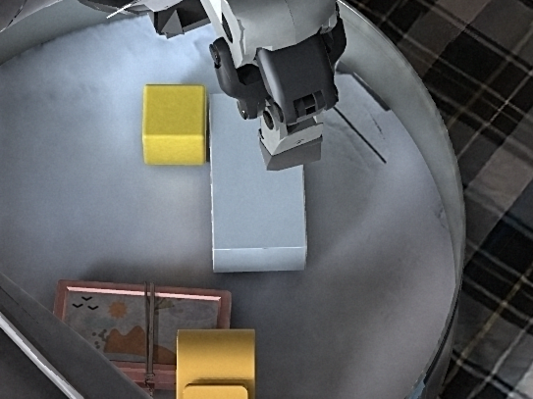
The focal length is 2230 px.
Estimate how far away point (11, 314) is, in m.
0.36
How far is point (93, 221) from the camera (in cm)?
97.7
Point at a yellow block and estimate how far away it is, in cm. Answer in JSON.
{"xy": [166, 110], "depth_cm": 97.3}
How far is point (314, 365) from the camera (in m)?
0.95
